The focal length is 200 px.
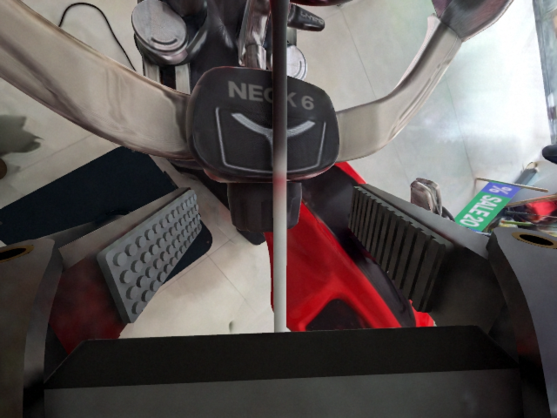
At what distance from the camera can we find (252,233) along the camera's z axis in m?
1.161

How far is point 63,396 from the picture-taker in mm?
19

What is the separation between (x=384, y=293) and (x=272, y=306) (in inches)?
8.65

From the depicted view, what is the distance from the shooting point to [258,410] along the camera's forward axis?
18 millimetres

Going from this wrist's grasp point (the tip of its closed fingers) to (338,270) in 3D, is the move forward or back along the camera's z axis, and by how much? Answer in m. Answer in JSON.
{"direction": "forward", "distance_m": 0.224}

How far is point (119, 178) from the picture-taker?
0.740 m

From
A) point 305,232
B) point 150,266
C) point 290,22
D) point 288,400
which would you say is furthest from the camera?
point 305,232

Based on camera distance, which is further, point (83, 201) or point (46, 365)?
point (83, 201)

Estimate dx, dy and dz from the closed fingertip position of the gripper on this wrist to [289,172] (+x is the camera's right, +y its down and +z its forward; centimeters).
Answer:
(0.8, -1.8, 1.1)

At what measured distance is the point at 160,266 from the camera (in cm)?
6.3

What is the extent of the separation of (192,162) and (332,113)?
0.692 feet

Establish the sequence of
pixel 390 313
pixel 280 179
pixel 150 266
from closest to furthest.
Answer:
pixel 150 266 < pixel 280 179 < pixel 390 313

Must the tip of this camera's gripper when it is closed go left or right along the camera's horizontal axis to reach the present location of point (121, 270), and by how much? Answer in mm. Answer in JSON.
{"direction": "left", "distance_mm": 37}

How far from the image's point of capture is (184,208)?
8.0 centimetres

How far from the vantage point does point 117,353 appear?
0.023 meters

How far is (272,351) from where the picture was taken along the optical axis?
23mm

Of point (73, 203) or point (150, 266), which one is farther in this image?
point (73, 203)

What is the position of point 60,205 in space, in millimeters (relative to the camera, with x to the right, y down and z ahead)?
(-765, -14, 688)

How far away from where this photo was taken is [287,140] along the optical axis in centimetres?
11.4

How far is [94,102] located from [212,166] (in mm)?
53

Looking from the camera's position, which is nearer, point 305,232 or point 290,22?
point 290,22

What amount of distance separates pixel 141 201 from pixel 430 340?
0.935 metres

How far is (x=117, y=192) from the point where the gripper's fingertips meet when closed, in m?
0.881

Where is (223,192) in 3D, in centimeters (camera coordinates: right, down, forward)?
(-30.2, -8.8, 107.0)

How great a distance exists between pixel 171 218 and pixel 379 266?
1.223 feet

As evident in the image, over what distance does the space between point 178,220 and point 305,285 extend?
33.0 centimetres

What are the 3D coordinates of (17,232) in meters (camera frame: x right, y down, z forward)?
(-0.873, 0.080, 0.657)
